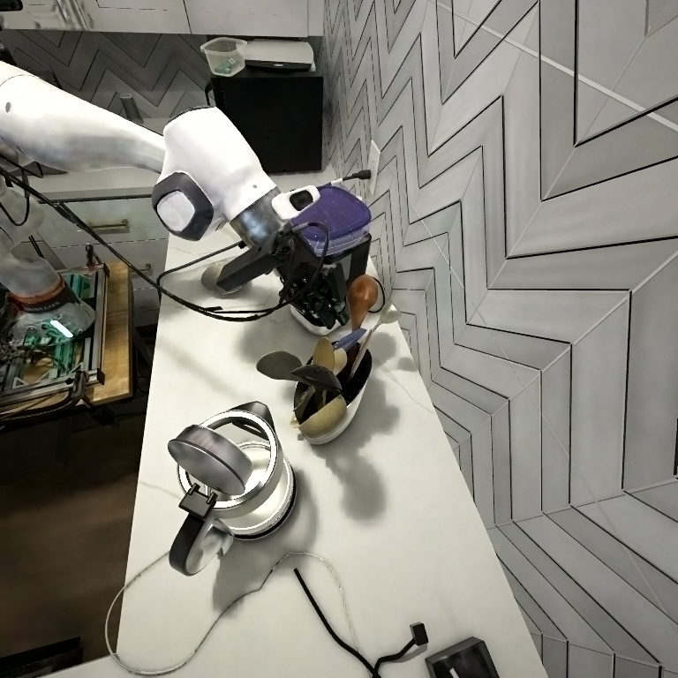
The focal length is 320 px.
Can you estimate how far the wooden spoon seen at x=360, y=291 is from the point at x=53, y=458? 143.2 cm
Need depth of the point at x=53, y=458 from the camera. 125.9 cm
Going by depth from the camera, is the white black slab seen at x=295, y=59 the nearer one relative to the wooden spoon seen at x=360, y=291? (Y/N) N
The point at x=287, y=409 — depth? 72.6 cm
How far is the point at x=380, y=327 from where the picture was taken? 88.4 cm
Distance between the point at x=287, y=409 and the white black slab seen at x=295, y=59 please 119.4 cm
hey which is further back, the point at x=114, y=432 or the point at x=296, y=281 The point at x=114, y=432
